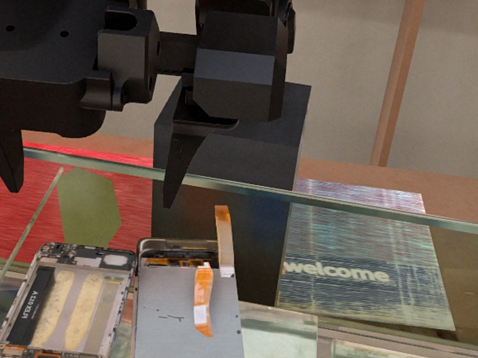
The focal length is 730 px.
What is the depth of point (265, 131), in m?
0.710
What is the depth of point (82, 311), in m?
0.468
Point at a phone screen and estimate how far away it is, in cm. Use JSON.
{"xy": [164, 242], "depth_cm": 54.5}
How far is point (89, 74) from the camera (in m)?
0.258
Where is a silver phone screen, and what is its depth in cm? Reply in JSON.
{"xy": [179, 343], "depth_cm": 45.8}
